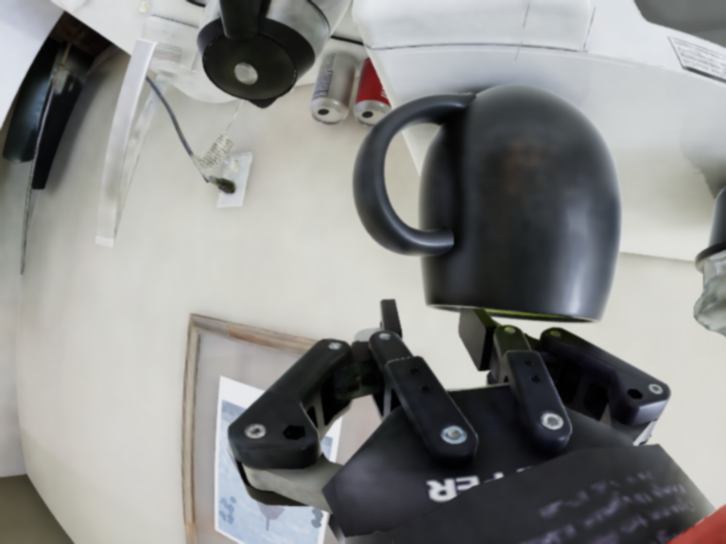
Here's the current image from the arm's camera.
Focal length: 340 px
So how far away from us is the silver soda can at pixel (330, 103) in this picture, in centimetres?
From the lens, the silver soda can at pixel (330, 103) is about 49.2 centimetres away.
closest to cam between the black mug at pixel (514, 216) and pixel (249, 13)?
Comparing how far the black mug at pixel (514, 216) and pixel (249, 13) are from the camera, the nearer is the black mug at pixel (514, 216).
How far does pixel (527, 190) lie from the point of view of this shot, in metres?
The depth of pixel (527, 190) is 0.109 metres.
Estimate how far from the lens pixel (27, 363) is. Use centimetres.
From where the picture was taken, pixel (27, 363) is about 102.7 centimetres away.
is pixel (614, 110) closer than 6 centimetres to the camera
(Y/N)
N
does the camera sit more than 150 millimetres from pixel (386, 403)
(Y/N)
N
